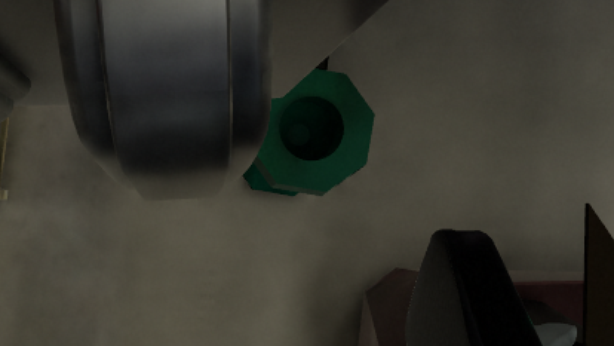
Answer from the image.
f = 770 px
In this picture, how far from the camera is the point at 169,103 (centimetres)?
About 6.5 centimetres

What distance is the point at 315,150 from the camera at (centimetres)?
About 85.1 centimetres

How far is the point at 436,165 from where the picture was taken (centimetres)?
About 103.6 centimetres

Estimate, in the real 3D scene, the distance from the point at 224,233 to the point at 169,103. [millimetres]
About 927 millimetres

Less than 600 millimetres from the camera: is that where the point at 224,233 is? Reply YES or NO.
NO

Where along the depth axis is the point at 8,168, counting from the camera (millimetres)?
About 935 millimetres

